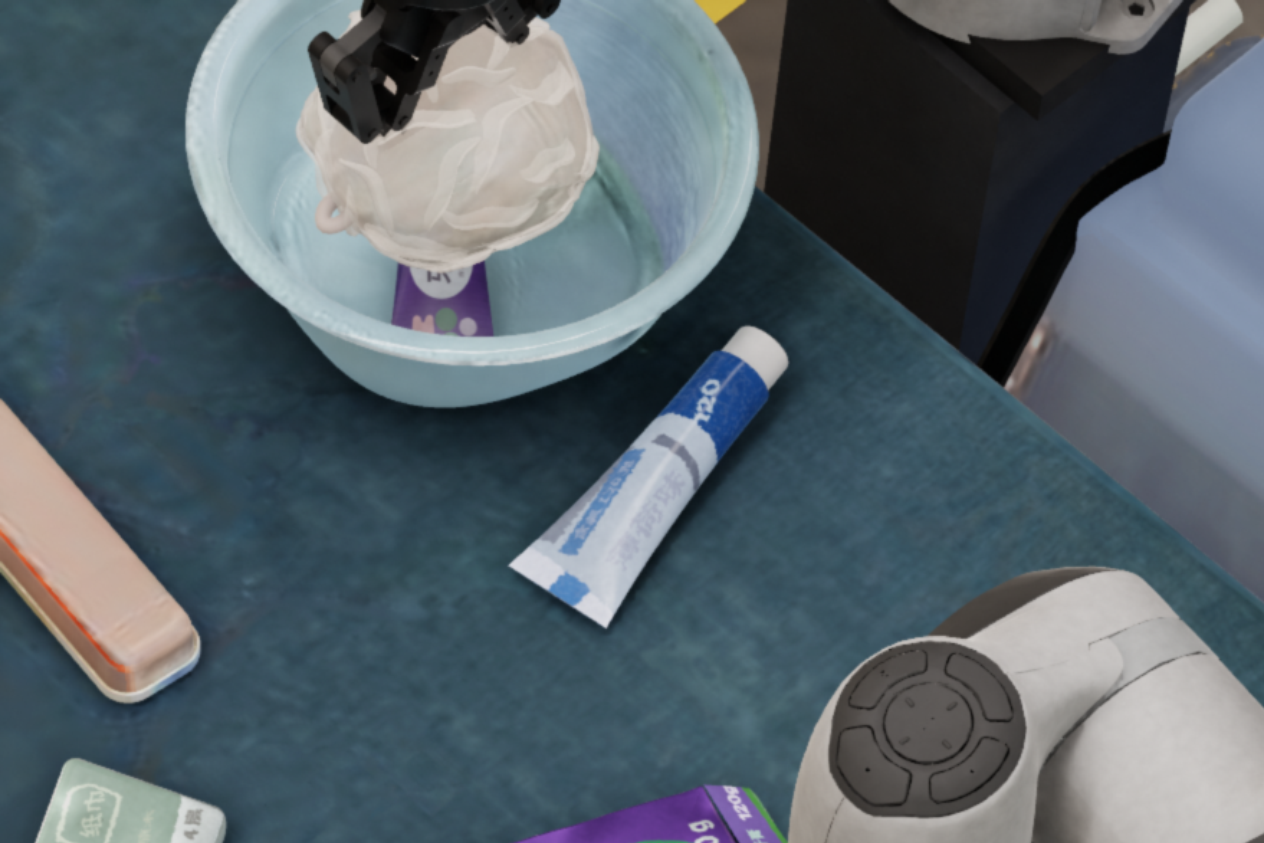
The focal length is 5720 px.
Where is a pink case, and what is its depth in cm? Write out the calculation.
Position in the image: (99, 564)
Opposite edges: (25, 589), (106, 519)
Apparent size = √((106 - 25)² + (589 - 519)²) = 107 px
Physical size ≈ 4.7 cm
Distance = focal length · physical size / apparent size = 5720 · 4.7 / 107 = 251.3 cm
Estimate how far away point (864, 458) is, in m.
2.609
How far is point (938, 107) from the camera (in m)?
2.768
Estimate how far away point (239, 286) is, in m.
2.639
